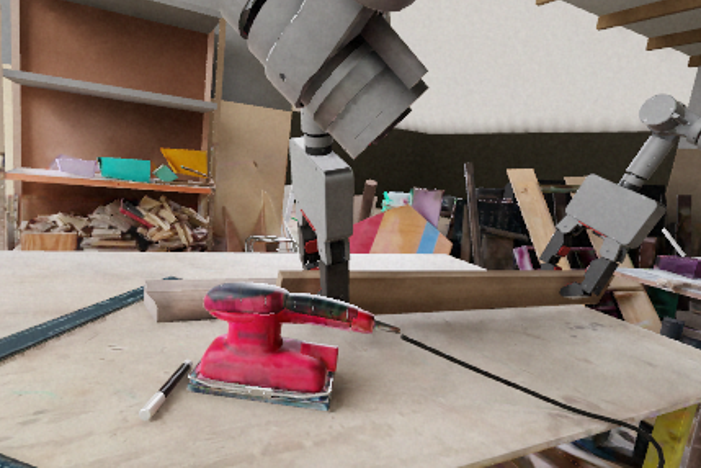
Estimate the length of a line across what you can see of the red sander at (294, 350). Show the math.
Real span ≈ 14.6 cm
Endpoints: (286, 405), (303, 293)
Apparent span = sqrt((303 - 286)^2 + (405 - 293)^2) = 113 px
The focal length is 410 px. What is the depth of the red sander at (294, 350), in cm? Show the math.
Depth = focal length * real span / apparent span = 410 * 14.6 / 113 = 53.0 cm
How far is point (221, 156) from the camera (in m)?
2.512
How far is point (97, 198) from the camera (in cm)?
224.7
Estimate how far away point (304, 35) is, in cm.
25.8
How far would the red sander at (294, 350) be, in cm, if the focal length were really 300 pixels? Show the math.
Depth = focal length * real span / apparent span = 300 * 14.6 / 113 = 38.8 cm
